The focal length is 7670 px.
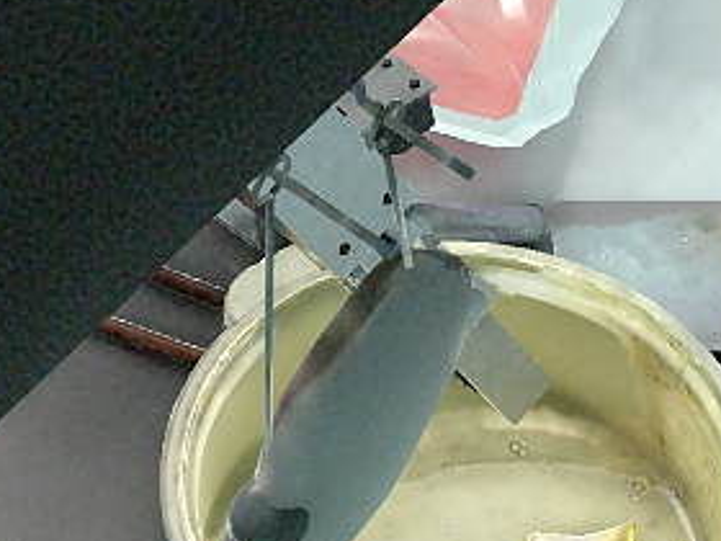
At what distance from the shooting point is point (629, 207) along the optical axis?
2.894m

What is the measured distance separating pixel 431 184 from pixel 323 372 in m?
0.609

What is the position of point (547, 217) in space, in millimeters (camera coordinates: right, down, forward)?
(70, -20, 2892)

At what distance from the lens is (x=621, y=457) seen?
2.828m

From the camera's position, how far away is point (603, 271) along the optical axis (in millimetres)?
2875

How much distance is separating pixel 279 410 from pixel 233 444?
1.636 ft

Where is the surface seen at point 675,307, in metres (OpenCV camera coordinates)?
(0.118, 0.014, 2.867)

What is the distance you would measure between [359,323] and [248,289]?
19.48 inches

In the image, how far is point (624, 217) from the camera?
2.891m

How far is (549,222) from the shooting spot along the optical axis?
2891 millimetres

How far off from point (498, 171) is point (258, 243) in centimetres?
10.2

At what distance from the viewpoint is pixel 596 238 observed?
2.884m

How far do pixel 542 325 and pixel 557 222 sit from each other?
81 millimetres

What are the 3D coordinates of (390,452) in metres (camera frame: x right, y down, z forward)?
(0.009, 0.055, 2.336)

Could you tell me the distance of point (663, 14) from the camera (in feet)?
9.690

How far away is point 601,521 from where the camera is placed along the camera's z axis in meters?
2.810

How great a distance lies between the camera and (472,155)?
114.48 inches
